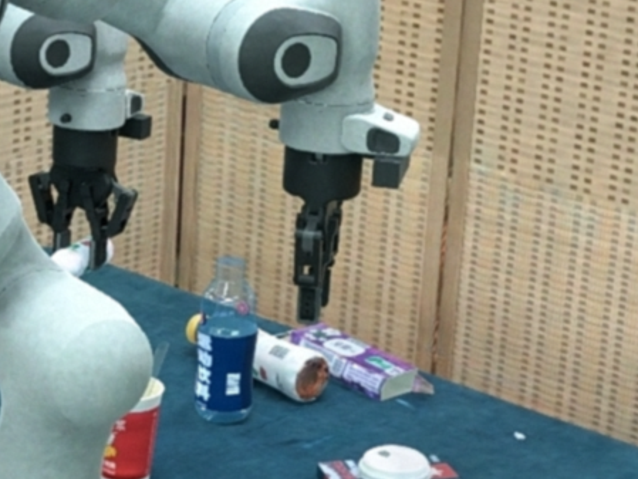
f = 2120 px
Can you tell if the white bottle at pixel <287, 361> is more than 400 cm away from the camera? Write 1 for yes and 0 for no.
0

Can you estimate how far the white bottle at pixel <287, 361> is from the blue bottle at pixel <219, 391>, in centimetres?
about 12 cm

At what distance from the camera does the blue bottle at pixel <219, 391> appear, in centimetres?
about 251 cm

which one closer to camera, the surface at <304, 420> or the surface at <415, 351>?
the surface at <304, 420>

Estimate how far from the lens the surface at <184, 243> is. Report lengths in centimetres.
about 341 cm

